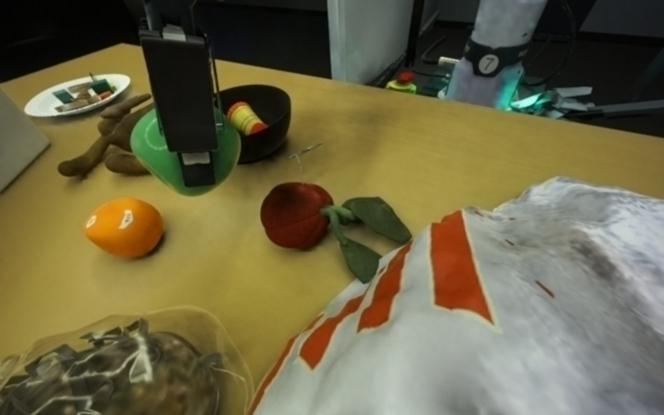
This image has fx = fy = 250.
[request] How far away from the viewer does the spot at (488, 413) sit (cm)?
[reply] 11.1 centimetres
[request] At what distance from the camera does the orange fruit at (105, 227) appear (cm)?
[reply] 27.1 centimetres
[request] What is the depth value of the spot at (5, 178) (cm)?
[reply] 41.3 centimetres
[request] Which has the larger distance to the camera, the spot at (87, 62) or the spot at (549, 406)?
[reply] the spot at (87, 62)
[request] Along the viewing direction, how far away is the spot at (449, 216) (cm)?
[reply] 23.9 centimetres
